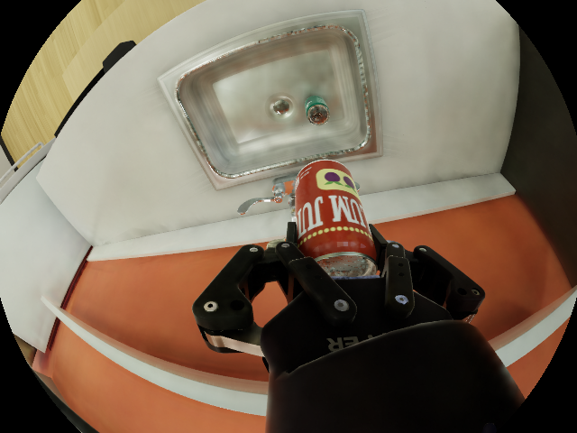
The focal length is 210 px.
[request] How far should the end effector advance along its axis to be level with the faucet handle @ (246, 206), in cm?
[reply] Around 33.5 cm forward.
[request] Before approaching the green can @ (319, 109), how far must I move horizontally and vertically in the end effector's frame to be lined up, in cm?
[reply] Shift 3.1 cm right and 14.9 cm up.
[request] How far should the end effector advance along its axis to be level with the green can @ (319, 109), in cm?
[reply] Around 33.2 cm forward.
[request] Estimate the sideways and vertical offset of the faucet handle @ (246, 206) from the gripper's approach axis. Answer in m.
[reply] Go 0.146 m left and 0.086 m down.
